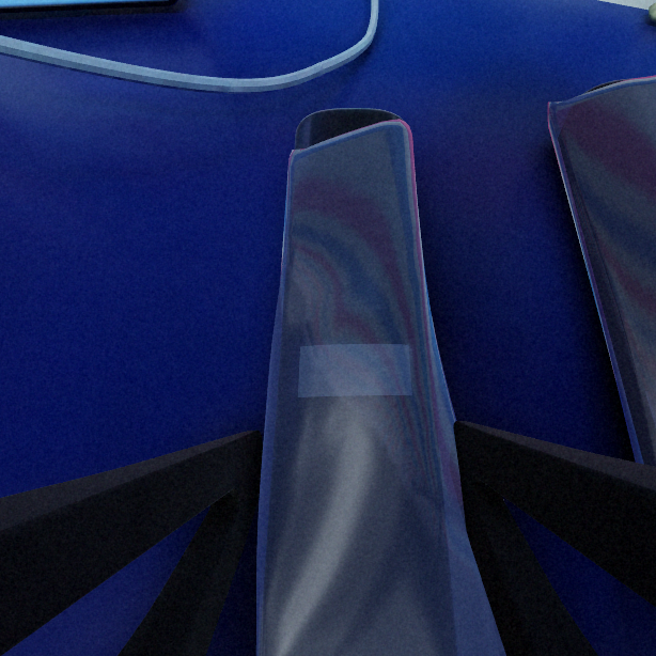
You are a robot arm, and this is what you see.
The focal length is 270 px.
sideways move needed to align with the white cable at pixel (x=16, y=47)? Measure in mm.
89 mm left
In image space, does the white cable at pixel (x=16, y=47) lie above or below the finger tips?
above
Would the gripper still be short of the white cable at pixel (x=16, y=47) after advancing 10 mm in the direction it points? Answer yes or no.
yes
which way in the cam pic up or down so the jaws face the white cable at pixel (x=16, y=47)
up
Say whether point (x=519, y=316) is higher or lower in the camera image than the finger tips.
higher
